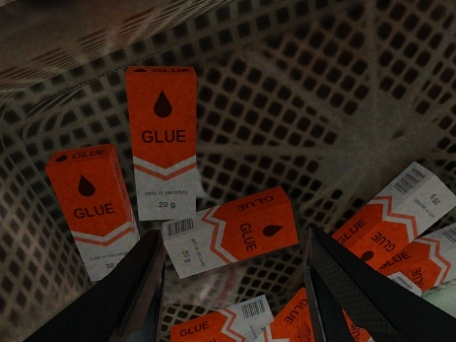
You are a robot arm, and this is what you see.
Find the true width of the loose glue box near column 171, row 121. Tell me briefly. About 37 mm, judging by the image.
How far away from the viewer does the loose glue box near column 171, row 121 sit? Tell me briefly. Approximately 198 mm.
Say the depth of the loose glue boxes near column 370, row 237. Tell me briefly. Roughly 262 mm from the viewpoint.
